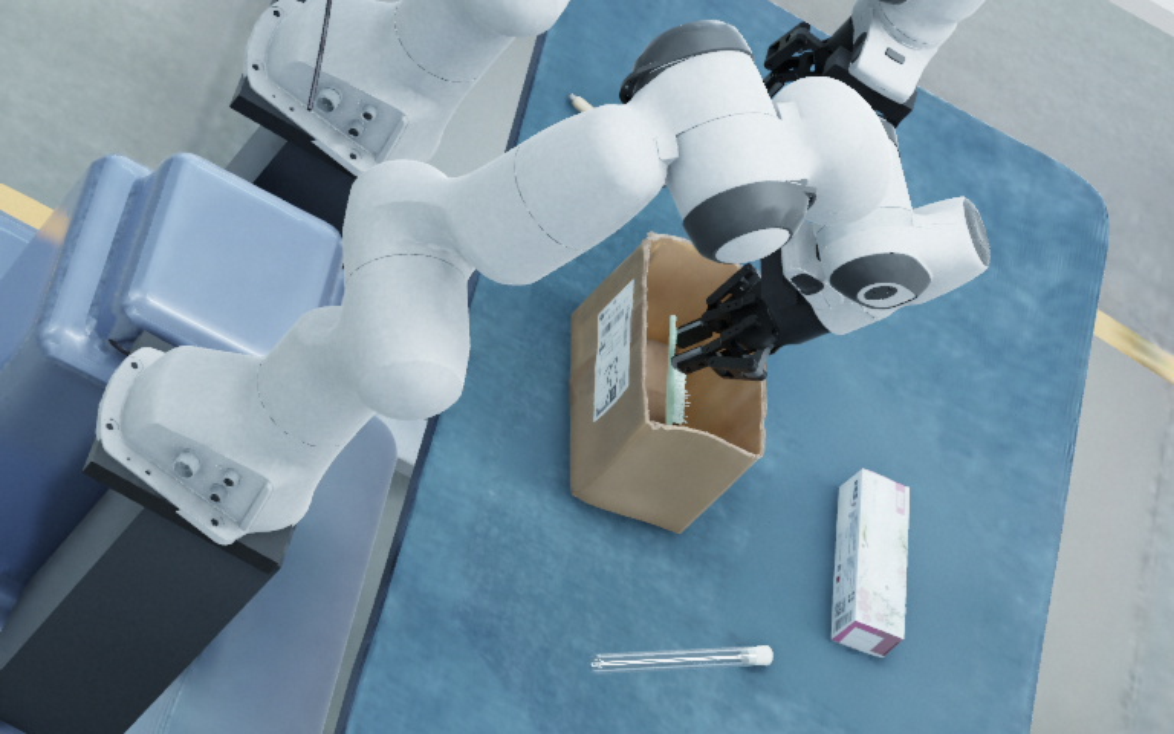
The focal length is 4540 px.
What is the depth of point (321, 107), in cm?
455.8
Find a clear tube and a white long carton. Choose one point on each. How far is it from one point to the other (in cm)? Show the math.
Clear tube: at (706, 658), depth ≈ 448.7 cm
White long carton: at (856, 563), depth ≈ 462.5 cm
Gap in the image plane ≈ 17.9 cm
Depth gap = 462.5 - 448.7 = 13.8 cm
Total distance = √(gap in the image plane² + depth gap²) = √(17.9² + 13.8²) = 22.6 cm
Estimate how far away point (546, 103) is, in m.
4.799
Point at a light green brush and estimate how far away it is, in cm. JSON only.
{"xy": [677, 376], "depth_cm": 455.2}
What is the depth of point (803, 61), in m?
4.465
